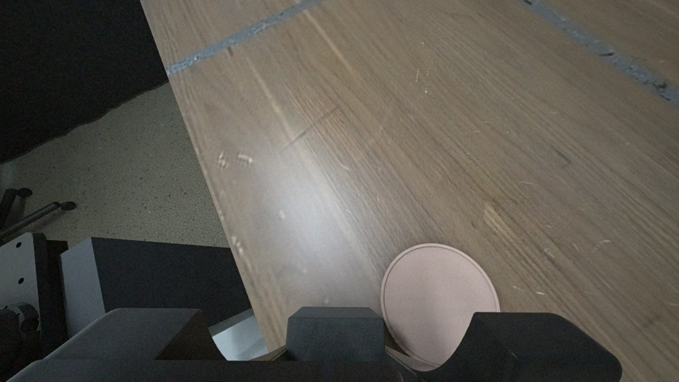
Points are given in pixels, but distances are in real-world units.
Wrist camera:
How far would I have to move to get from point (303, 341) to point (239, 325) in a straight line? Roughly is fine. Answer: 68 centimetres
Does the gap between the lens and point (111, 202) exceed 80 centimetres? Answer: yes
Find which of point (578, 227) and point (239, 325) lies farther from the camera. Answer: point (239, 325)
For point (303, 341) and point (508, 263), whose distance to the camera is larger? Answer: point (508, 263)
Is point (494, 155) less than 50 centimetres away from where the picture was taken? Answer: yes
